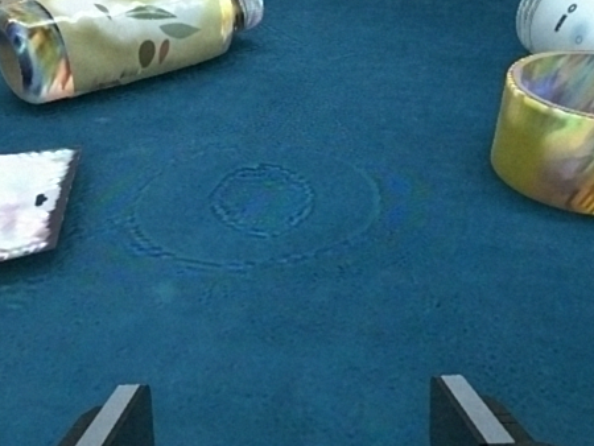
- Would the gripper still be short of point <132, 79> after advancing 50 centimetres in the direction it points?
- no
- To aim at the yellow drink bottle @ <108, 49>, where should the TCP go, across and up or down, in centimeters?
- left by 11.6 centimetres, then up by 12.9 centimetres
- For alignment with point <132, 79>, what lateral step should the arm take, in centimeters?
- left by 10.6 centimetres
